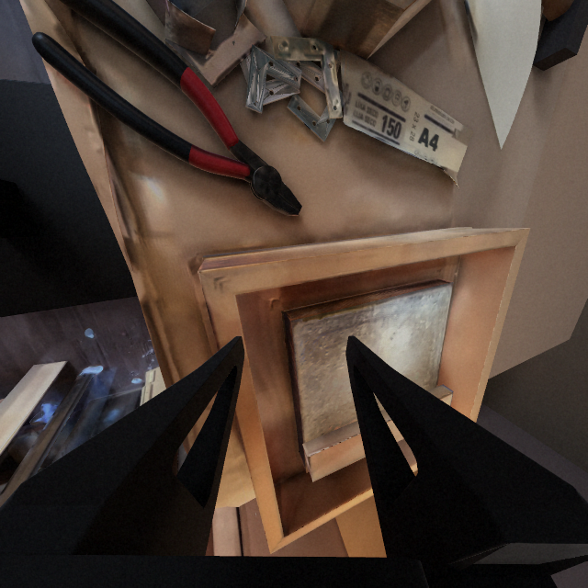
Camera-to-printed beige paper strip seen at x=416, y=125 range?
That's 20.3cm.
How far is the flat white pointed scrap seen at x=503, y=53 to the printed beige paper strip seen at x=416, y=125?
Straight line: 12.2cm.
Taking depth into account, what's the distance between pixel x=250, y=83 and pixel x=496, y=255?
Roughly 29.0cm.
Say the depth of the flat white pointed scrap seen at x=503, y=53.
Roughly 20.7cm.
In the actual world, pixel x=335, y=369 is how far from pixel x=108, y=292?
Roughly 86.1cm in a straight line.
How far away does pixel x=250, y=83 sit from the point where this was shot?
It's roughly 14.6cm from the lens.
